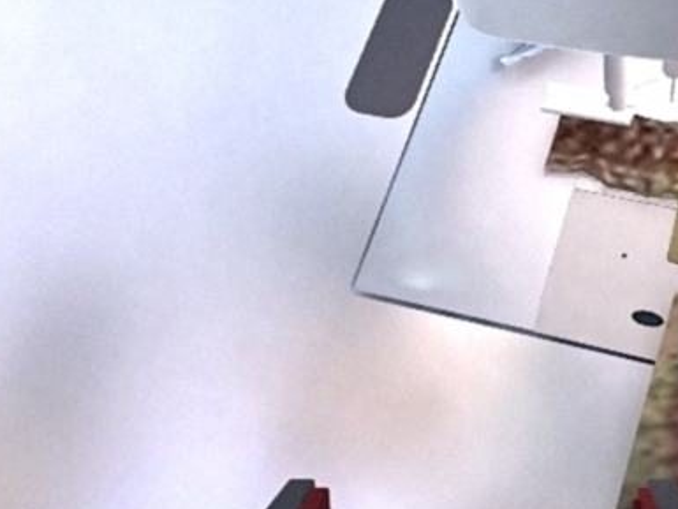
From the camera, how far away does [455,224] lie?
228 mm

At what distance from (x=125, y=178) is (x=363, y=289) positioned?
99 millimetres

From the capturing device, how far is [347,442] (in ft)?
0.70

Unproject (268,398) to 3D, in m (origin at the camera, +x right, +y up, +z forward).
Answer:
(-0.018, -0.043, 0.226)

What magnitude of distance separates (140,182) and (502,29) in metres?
0.16

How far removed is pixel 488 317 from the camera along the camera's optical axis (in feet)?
0.69

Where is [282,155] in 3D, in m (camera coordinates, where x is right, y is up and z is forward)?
(-0.016, 0.033, 0.260)

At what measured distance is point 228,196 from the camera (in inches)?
10.28

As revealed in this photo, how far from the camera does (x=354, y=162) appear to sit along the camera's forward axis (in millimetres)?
250

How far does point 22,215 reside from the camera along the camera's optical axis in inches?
11.30

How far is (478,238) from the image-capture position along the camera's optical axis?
0.732 feet

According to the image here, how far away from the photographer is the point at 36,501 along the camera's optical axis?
9.43 inches

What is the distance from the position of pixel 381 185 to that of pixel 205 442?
0.308ft
